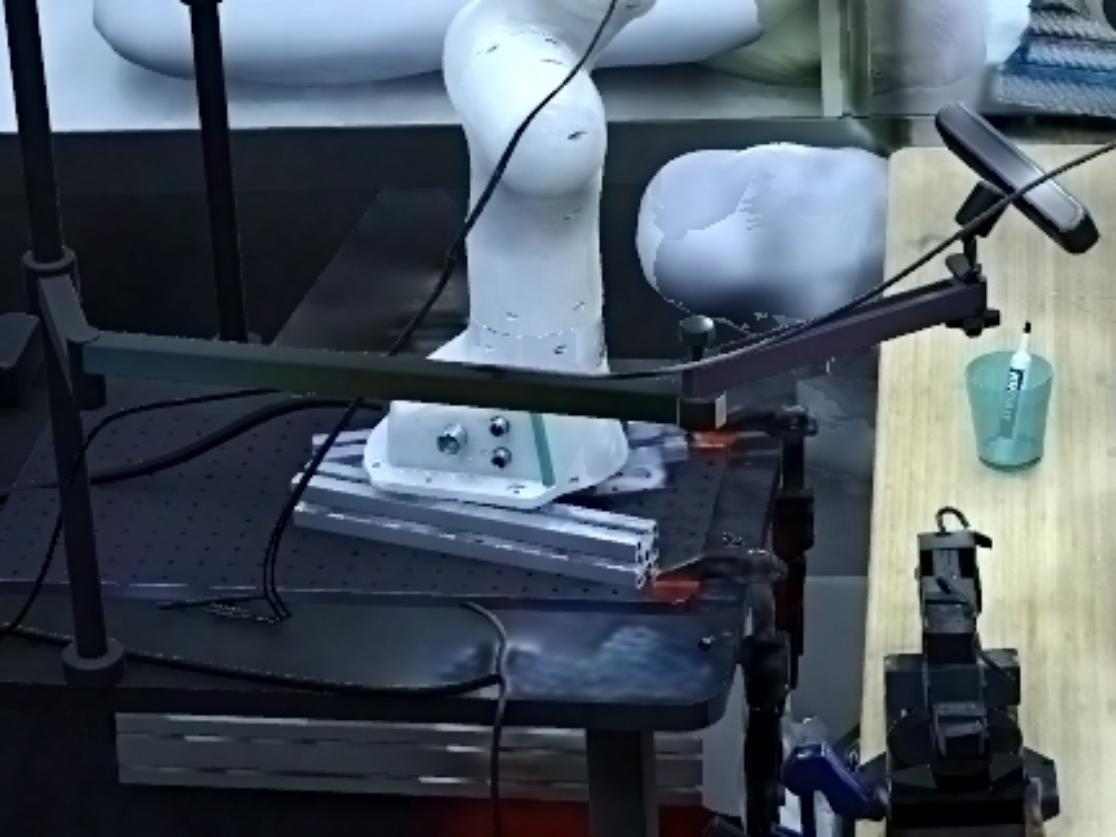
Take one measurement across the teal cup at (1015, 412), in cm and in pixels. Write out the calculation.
Real size ≈ 6.5 cm
Opposite edges: (971, 412), (1048, 412)
Apparent size = 1048 − 971 = 77 px
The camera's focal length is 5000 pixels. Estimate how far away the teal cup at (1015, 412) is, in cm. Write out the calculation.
Depth = focal length × real size / apparent size = 5000 × 6.5 / 77 = 422.1 cm
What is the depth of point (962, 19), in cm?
490.4
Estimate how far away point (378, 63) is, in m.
4.88
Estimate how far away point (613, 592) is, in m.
4.15
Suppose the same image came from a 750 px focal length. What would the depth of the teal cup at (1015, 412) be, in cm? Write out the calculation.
Depth = focal length × real size / apparent size = 750 × 6.5 / 77 = 63.3 cm
